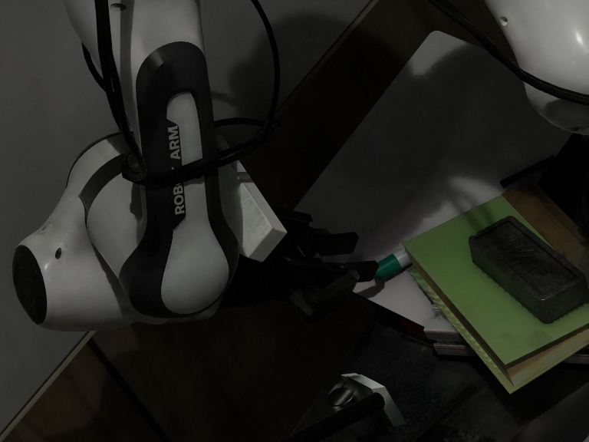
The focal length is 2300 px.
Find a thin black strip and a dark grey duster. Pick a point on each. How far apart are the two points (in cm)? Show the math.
Thin black strip: at (537, 166), depth ≈ 220.9 cm
Dark grey duster: at (495, 248), depth ≈ 207.7 cm
Offset in the image plane ≈ 9.2 cm
Depth offset = 220.9 − 207.7 = 13.2 cm
Total distance = √(offset in the image plane² + depth offset²) = √(9.2² + 13.2²) = 16.1 cm
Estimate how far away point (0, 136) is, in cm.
219.7
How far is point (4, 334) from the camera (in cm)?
227.5
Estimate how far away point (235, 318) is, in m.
2.505
